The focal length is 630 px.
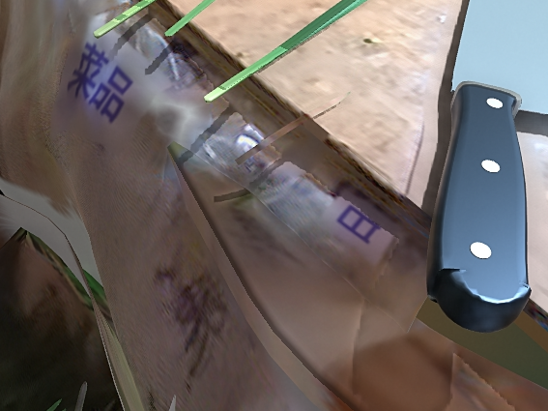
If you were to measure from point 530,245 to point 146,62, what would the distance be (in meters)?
0.190

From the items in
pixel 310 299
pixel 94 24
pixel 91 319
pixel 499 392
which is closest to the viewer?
pixel 499 392

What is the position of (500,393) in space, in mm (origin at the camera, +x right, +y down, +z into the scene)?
(74, 61, 202)

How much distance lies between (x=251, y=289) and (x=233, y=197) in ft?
0.150

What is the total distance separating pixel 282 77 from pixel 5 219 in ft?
1.430

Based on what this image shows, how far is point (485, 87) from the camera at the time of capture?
0.249m

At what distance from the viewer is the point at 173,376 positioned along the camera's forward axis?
0.277 metres

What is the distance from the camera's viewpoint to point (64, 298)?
579 millimetres

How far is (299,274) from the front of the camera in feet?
0.756

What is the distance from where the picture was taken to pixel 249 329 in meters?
0.256

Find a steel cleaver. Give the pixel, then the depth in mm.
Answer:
(507, 52), 286 mm

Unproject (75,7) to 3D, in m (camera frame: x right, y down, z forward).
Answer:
(-0.103, -0.103, 0.332)

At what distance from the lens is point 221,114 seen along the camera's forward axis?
0.279 m

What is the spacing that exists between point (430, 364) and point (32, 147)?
12.47 inches

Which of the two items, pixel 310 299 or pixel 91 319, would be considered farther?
pixel 91 319

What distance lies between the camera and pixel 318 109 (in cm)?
25.3

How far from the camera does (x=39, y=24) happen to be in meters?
0.407

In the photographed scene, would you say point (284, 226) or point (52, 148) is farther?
point (52, 148)
